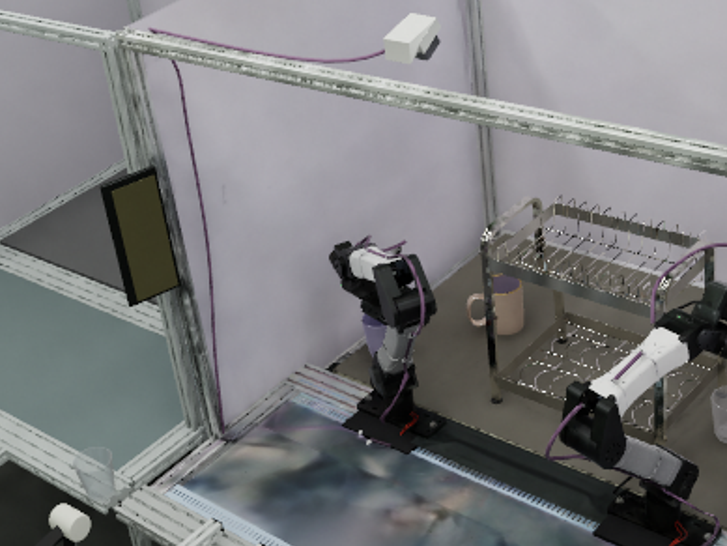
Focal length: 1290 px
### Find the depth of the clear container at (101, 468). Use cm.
262 cm

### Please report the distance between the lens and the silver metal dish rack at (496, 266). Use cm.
262 cm

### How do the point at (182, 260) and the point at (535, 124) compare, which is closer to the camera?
The point at (535, 124)

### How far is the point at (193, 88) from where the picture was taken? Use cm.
255 cm

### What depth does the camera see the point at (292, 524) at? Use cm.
256 cm

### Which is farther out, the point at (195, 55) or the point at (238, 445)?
The point at (238, 445)

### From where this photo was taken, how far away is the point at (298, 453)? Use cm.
274 cm

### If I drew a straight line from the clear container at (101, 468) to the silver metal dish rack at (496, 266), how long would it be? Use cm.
90 cm

